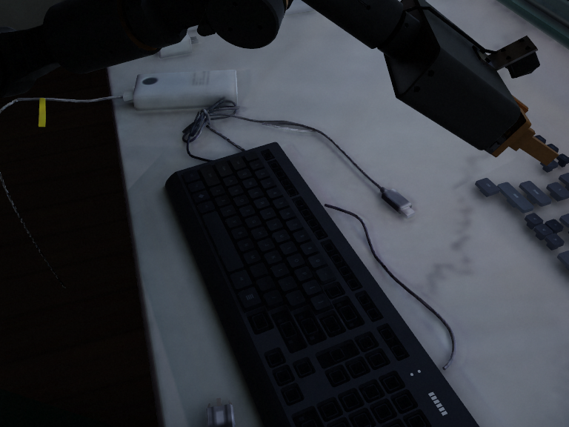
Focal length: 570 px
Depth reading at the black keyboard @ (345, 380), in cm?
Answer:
47.9 centimeters
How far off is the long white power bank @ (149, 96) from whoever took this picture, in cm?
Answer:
80.2 centimeters
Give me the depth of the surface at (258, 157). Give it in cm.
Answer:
70.3 centimeters
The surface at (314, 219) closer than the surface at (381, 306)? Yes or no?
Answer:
No
